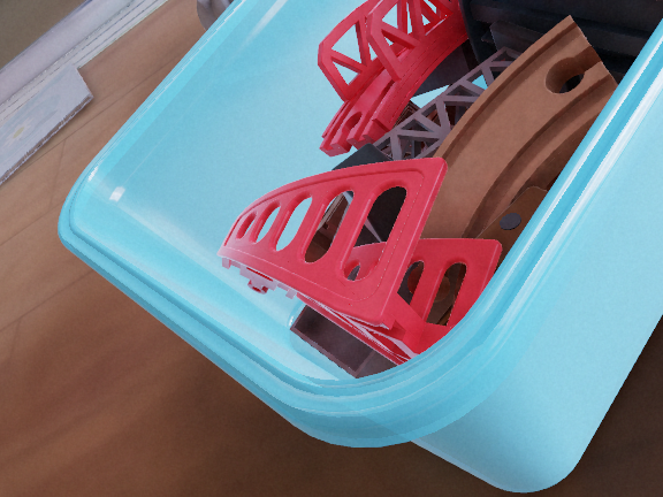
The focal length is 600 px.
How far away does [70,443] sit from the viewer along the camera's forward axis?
385mm

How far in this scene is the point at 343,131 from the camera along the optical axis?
0.923 ft

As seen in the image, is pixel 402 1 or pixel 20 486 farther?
pixel 20 486

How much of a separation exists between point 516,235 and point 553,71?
63 millimetres

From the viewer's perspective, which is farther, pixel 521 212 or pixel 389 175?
pixel 521 212

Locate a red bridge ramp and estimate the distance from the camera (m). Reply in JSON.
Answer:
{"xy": [372, 320], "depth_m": 0.145}

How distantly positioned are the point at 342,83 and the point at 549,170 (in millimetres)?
125

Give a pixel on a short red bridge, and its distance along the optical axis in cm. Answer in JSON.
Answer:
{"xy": [385, 88], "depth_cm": 27.5}

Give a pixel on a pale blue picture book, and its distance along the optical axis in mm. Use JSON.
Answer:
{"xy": [9, 138], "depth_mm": 844}

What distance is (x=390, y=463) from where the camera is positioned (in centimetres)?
26.6

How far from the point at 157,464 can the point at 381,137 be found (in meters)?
0.222

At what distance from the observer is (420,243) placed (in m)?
0.208

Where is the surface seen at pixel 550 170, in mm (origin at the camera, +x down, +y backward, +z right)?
(-26, -207, 73)

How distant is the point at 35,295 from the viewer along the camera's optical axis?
1.758 ft

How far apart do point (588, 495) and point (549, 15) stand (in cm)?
18.3

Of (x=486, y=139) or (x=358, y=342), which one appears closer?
(x=486, y=139)

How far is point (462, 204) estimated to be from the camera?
0.218m

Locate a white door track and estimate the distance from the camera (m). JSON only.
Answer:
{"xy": [126, 16], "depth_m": 0.930}

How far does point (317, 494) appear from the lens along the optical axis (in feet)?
0.901

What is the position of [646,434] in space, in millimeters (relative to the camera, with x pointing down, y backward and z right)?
(67, -224, 113)

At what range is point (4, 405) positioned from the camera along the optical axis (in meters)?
0.453
